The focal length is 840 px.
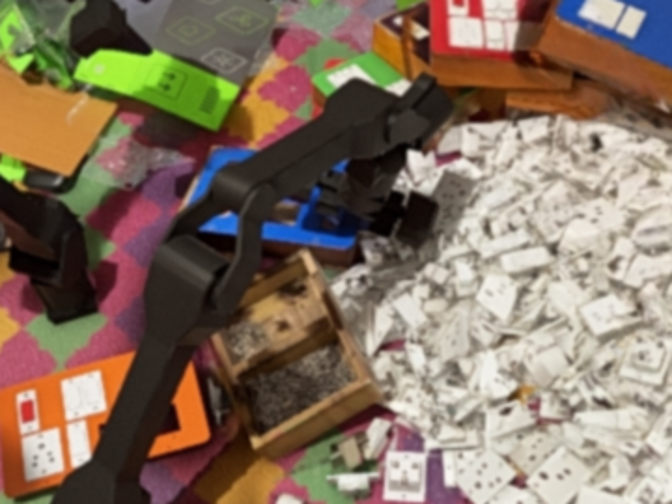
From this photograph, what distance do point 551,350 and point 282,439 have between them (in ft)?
1.04

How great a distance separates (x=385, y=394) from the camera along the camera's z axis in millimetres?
954

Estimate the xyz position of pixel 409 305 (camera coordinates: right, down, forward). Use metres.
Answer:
(0.089, 0.066, 1.014)

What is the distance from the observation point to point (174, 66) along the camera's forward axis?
4.343 feet

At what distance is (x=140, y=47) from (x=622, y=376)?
0.65m

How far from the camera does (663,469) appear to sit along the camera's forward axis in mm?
839

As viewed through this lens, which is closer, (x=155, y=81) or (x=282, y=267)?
(x=282, y=267)

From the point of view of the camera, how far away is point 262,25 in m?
1.39

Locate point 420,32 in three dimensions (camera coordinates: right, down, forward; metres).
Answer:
(0.115, -0.294, 1.178)

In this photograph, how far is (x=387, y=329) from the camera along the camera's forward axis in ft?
3.29

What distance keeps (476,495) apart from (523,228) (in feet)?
1.07

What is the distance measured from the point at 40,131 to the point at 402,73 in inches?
21.78

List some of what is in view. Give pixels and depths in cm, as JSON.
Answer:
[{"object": "box", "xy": [661, 8], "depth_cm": 104.5}, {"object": "socket", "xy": [488, 482], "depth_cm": 86.3}, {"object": "flat brown cardboard sheet", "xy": [49, 139], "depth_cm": 128.6}]

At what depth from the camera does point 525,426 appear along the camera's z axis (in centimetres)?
89.9

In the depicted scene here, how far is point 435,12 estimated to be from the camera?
3.688 feet

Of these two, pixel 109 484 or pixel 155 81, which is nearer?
pixel 109 484

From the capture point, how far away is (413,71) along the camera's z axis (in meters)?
1.17

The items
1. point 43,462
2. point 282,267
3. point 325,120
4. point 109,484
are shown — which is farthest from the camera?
point 282,267
